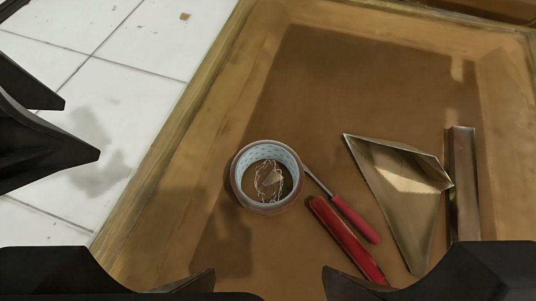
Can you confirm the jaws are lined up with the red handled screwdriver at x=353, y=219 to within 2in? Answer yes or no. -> No
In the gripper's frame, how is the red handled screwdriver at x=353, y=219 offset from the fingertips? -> 4.8in to the right, then 2.8in down, then 5.5in forward
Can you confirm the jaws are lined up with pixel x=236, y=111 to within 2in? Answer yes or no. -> No
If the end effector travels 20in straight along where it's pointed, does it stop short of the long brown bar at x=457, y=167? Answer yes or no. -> No
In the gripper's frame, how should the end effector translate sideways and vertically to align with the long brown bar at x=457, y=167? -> 11.6in to the right, then 0.7in down
